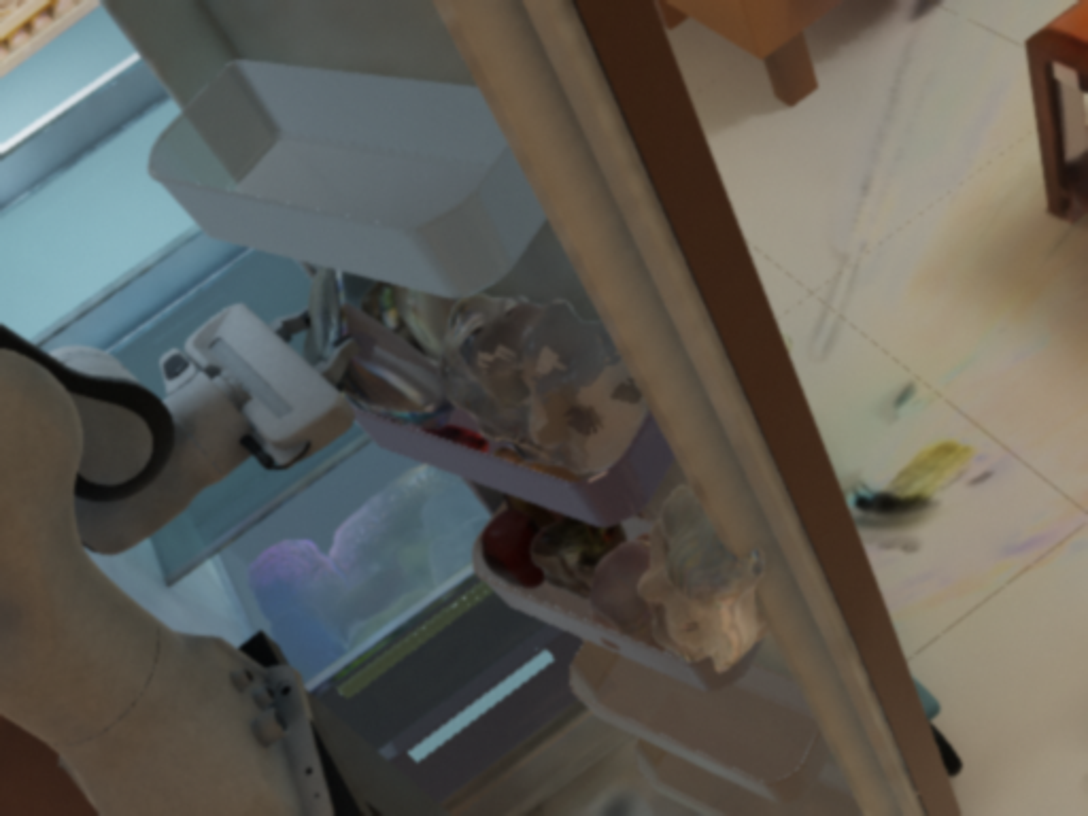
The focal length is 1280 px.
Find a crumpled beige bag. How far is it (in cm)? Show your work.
Position in the image: (698, 604)
Endpoints: (650, 542), (758, 640)
Size in pixels = √((758 - 650)² + (640 - 542)²) = 146 px
Physical size ≈ 15.7 cm
Depth = focal length · physical size / size in pixels = 1280 · 15.7 / 146 = 137.6 cm
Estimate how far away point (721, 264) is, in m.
1.02
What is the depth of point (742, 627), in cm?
132.7
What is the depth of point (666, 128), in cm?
92.0
